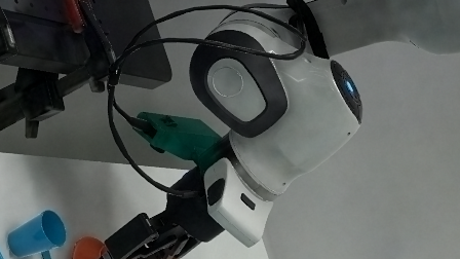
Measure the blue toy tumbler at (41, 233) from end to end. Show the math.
Physical size ≈ 6.3 cm
Opposite edges: (10, 249), (63, 223)
Apparent size = √((63 - 10)² + (249 - 223)²) = 59 px
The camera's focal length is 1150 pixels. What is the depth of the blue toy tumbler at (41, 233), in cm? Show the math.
Depth = focal length × physical size / apparent size = 1150 × 6.3 / 59 = 122.8 cm
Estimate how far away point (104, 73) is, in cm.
123.6
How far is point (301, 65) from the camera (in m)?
1.148
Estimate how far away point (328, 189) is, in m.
1.694
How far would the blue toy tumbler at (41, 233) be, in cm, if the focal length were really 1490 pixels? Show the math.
Depth = focal length × physical size / apparent size = 1490 × 6.3 / 59 = 159.1 cm
